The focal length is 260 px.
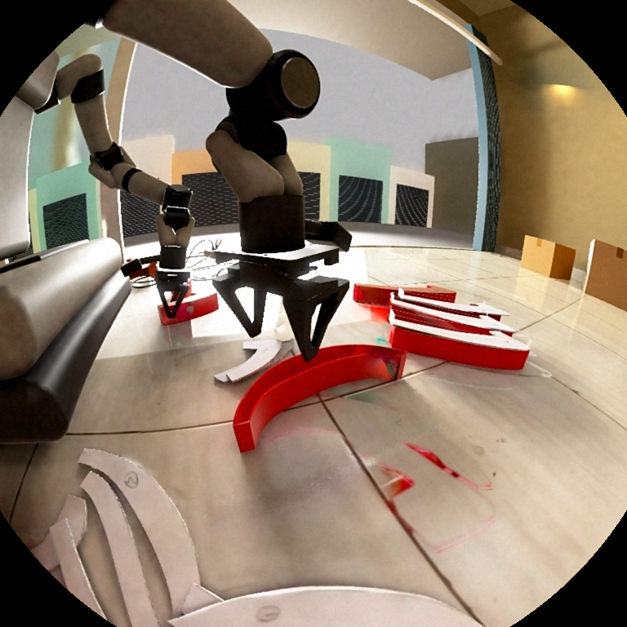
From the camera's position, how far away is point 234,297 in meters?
0.246

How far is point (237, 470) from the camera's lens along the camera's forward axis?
204 mm

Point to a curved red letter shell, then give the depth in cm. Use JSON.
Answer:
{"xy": [373, 364], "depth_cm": 33.5}

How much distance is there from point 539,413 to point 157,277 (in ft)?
2.298

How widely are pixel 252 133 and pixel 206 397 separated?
29.9 cm

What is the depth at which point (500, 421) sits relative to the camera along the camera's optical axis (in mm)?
244

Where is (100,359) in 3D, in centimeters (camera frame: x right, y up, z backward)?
(-38.5, -8.4, -34.4)

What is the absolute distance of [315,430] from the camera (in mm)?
258

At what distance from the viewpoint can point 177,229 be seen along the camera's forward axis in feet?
1.477

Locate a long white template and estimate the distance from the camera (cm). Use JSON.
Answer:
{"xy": [116, 518], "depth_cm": 12.1}

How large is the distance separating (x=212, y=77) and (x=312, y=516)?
1.137 feet

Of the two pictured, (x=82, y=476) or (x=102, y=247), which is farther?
(x=102, y=247)

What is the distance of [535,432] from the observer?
213 millimetres

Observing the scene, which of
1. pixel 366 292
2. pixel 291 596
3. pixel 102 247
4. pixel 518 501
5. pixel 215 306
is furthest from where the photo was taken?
pixel 366 292

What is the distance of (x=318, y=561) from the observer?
126 mm

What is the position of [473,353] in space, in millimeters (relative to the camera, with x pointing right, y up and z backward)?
(260, -65, -357)

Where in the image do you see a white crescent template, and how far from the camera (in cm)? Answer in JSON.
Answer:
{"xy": [168, 534], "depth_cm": 12.6}

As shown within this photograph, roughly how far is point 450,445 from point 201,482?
258mm

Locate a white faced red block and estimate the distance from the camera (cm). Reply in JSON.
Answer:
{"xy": [493, 357], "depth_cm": 34.5}

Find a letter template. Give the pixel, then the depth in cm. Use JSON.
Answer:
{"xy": [270, 350], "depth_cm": 39.9}

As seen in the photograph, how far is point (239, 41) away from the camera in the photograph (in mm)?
91

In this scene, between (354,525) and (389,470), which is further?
(389,470)
